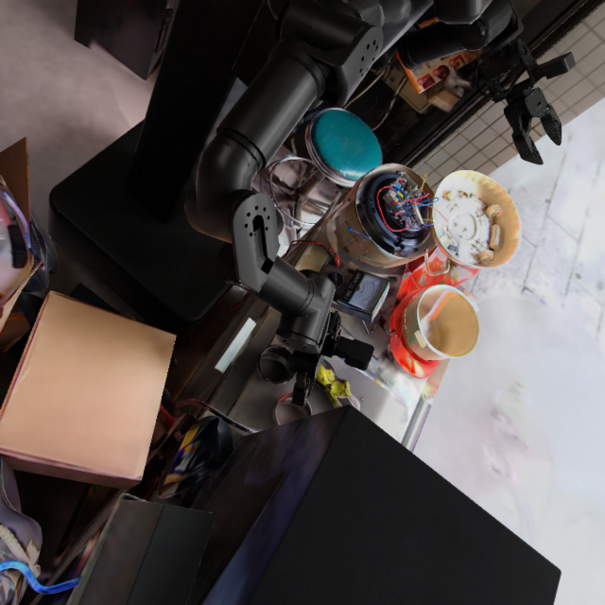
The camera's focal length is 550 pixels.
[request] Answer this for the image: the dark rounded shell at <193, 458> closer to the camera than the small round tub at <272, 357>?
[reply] Yes
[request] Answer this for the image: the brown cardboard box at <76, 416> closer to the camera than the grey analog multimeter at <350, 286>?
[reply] Yes
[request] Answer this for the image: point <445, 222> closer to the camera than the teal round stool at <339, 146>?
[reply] Yes
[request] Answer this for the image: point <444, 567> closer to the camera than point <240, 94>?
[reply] Yes
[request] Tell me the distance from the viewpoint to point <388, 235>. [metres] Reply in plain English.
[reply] Point <388, 235> appears at a camera distance of 1.33 m.
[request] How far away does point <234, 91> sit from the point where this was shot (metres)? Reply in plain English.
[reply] The camera sees point <234, 91> at a depth of 1.27 m.
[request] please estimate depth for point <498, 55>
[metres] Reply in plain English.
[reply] The estimated depth of point <498, 55> from the camera is 1.17 m.
